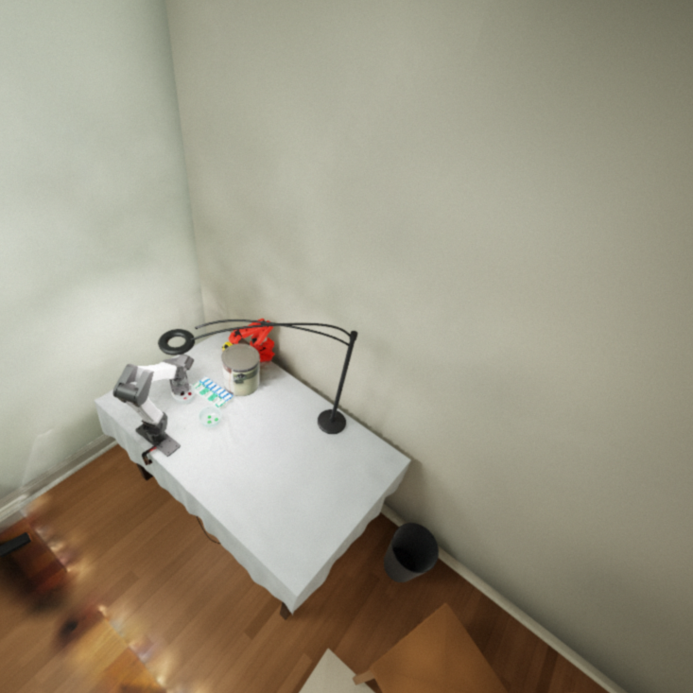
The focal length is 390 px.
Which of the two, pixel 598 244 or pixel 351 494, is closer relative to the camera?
pixel 598 244

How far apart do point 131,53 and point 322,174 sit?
80.0cm

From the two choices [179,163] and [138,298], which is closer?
[179,163]

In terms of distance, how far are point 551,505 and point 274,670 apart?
1.464m

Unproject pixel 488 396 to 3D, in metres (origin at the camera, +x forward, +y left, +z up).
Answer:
(1.449, -0.536, -0.198)

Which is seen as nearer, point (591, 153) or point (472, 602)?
point (591, 153)

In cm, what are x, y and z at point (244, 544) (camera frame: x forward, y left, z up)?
(141.0, 38.1, -74.7)

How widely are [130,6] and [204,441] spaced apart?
157.4cm

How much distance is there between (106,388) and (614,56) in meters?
2.410

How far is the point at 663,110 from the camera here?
2.746ft

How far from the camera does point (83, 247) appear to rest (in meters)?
1.675

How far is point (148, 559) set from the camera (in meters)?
1.954

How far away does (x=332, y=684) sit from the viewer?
1693 millimetres

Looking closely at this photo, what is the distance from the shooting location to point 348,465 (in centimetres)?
171.6

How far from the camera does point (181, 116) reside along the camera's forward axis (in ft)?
5.671

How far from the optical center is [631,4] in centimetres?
80.3

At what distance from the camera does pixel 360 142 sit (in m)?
1.287

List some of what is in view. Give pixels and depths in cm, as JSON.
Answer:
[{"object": "large can", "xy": [243, 382], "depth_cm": 182.4}]
